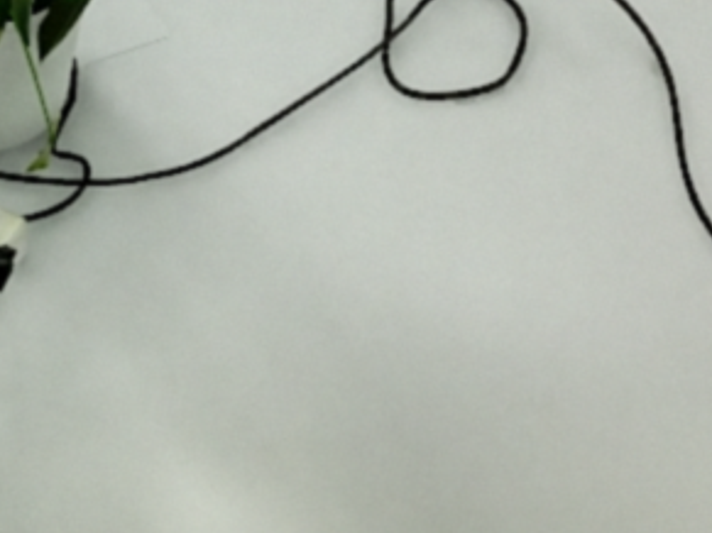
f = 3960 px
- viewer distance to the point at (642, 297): 7.9 ft
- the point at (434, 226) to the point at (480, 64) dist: 0.5 ft
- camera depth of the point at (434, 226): 8.0 ft
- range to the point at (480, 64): 8.3 ft
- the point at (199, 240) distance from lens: 7.9 ft
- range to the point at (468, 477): 7.6 ft
